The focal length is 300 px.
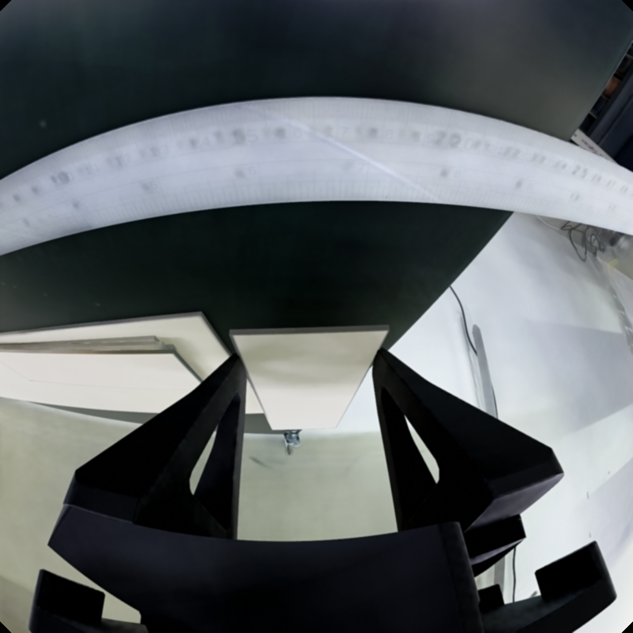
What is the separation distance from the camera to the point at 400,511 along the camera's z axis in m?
0.082

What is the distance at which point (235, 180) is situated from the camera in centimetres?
6.7

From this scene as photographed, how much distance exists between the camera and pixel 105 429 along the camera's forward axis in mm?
321

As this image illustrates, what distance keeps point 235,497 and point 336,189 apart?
0.099 metres

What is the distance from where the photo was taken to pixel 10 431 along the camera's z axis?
0.258 m

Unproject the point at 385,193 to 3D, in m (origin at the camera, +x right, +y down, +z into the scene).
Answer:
(0.018, -0.032, 0.072)

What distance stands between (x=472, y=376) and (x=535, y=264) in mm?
651

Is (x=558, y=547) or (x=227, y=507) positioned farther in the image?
(x=558, y=547)

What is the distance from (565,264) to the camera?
992 millimetres

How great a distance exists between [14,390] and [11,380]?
0.061 m

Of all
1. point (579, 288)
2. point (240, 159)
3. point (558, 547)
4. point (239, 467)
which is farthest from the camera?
point (579, 288)

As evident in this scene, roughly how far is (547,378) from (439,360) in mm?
358

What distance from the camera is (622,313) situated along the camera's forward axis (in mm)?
1025

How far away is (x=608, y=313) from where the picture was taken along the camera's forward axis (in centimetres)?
93.6

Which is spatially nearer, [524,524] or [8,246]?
[8,246]

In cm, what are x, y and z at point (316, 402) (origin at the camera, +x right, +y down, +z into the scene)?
(0.0, 4.7, 16.2)

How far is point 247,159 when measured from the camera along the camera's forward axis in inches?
2.44
